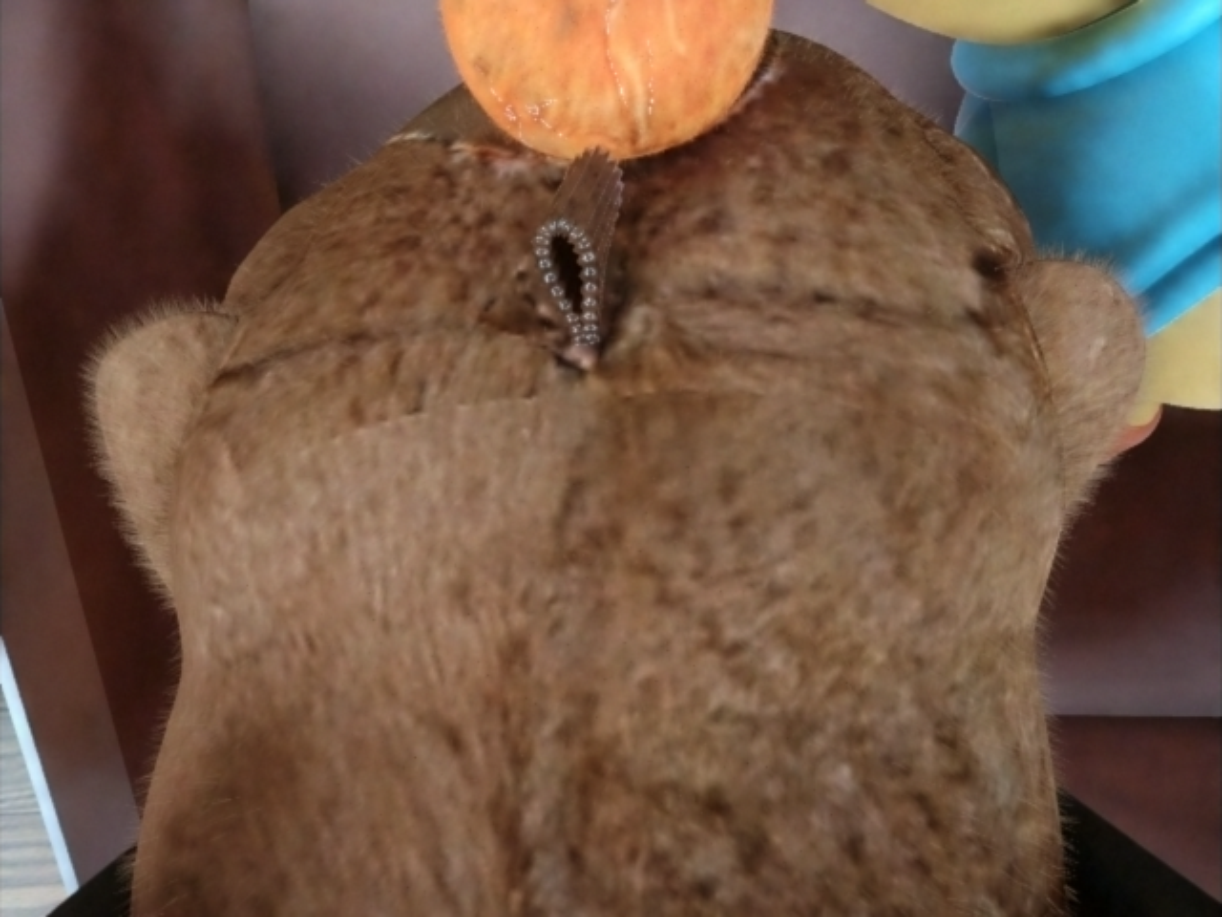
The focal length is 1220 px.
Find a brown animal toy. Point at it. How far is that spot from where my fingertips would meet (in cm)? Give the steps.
Where the fingertips would meet: at (620, 863), depth ≈ 9.9 cm
Brown animal toy: at (688, 325), depth ≈ 6.8 cm
Ahead = object depth - fingertip depth = 6.8 - 9.9 = -3.1 cm
Right of the fingertips ≈ 0.4 cm
Down from the fingertips ≈ -4.1 cm
Straight-line distance = sqrt(ahead^2 + right^2 + down^2) = sqrt((-3.1)^2 + 0.4^2 + (-4.1)^2) = 5.2 cm
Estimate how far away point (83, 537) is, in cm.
12.6
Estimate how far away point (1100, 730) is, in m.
0.212
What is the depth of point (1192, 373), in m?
0.140
